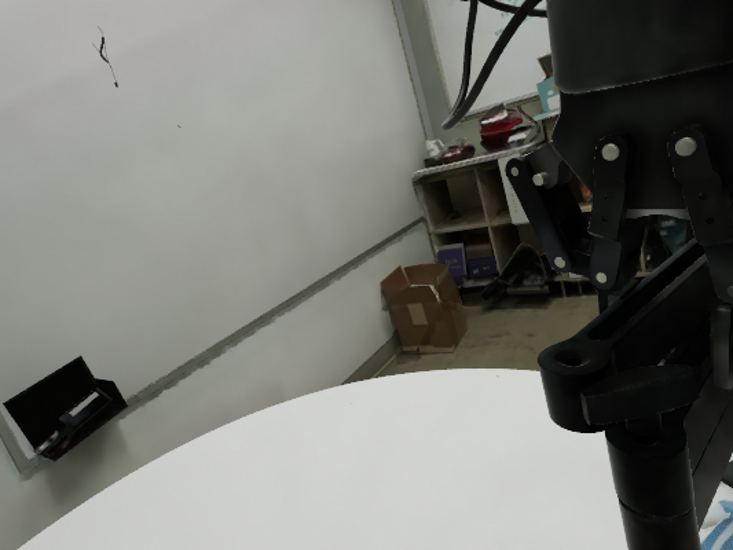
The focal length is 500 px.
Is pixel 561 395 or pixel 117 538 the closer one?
pixel 561 395

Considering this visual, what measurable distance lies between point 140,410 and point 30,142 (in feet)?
2.550

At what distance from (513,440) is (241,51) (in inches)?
68.85

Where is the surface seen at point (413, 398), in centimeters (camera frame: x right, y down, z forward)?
(6.2, 16.4, 67.0)

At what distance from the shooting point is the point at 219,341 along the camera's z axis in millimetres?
1662

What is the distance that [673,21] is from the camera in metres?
0.149

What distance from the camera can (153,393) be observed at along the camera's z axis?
1479 millimetres

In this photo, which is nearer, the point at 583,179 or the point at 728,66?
the point at 728,66

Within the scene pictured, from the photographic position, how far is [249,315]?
1.773 metres

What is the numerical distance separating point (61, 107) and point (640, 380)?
1.544 metres

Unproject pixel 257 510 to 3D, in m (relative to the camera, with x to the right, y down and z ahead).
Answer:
(-0.117, 0.253, 0.536)

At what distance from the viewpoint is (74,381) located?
4.256 feet

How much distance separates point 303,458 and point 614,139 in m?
0.527

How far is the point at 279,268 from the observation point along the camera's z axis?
6.246 ft

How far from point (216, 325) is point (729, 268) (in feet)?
5.301

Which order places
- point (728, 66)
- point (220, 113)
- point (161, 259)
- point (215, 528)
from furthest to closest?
point (220, 113)
point (161, 259)
point (215, 528)
point (728, 66)

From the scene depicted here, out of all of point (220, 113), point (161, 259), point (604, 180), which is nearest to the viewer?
point (604, 180)

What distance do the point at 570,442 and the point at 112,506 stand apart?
547 mm

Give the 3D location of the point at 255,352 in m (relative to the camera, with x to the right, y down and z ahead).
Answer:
(-0.401, 0.278, 1.792)

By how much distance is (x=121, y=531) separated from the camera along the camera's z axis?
1.861 feet

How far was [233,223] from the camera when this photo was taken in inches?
68.69

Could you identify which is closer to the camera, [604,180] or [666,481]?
[666,481]

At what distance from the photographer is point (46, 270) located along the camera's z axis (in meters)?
1.267
